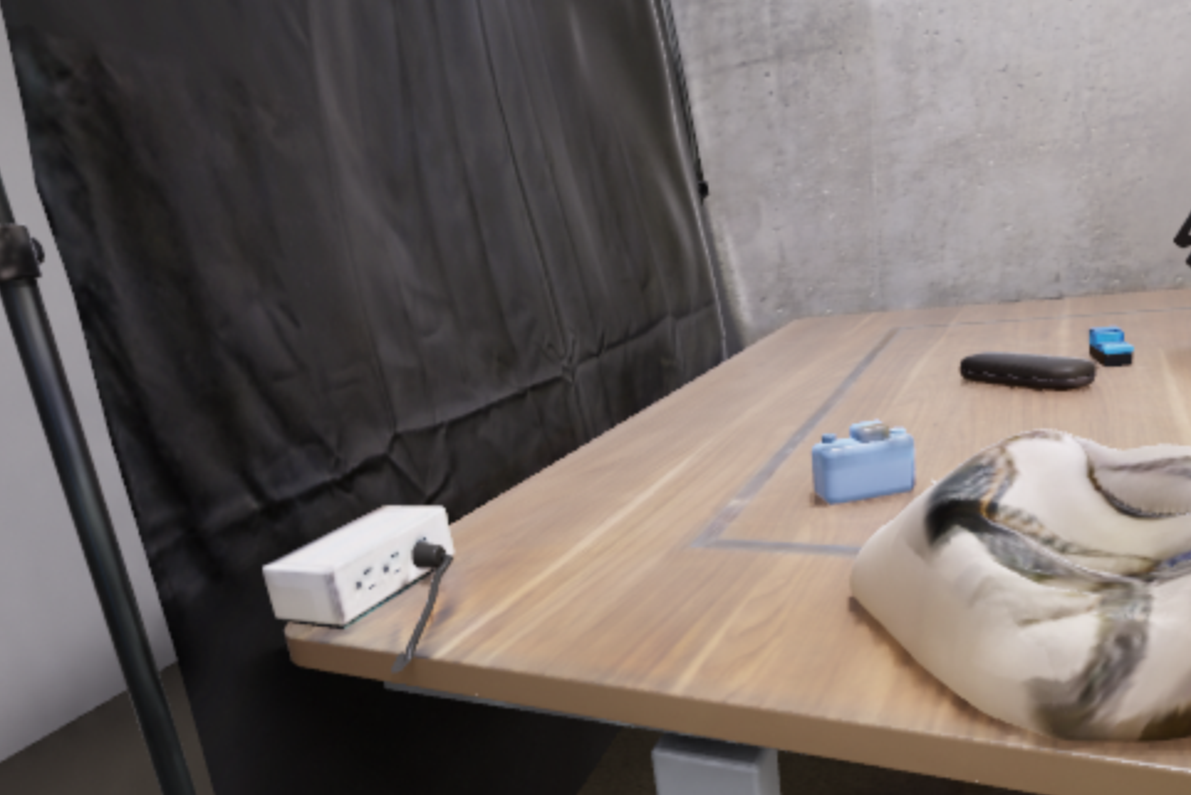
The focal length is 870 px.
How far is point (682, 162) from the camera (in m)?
1.743
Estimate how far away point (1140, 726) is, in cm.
38.4
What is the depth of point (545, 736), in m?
1.141
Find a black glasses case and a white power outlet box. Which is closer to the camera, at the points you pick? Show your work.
Black glasses case: pixel (1058, 367), depth ~ 97.0 cm
White power outlet box: pixel (377, 546), depth ~ 66.1 cm
Compare the depths: 66.1 < 97.0
Closer to the camera: white power outlet box
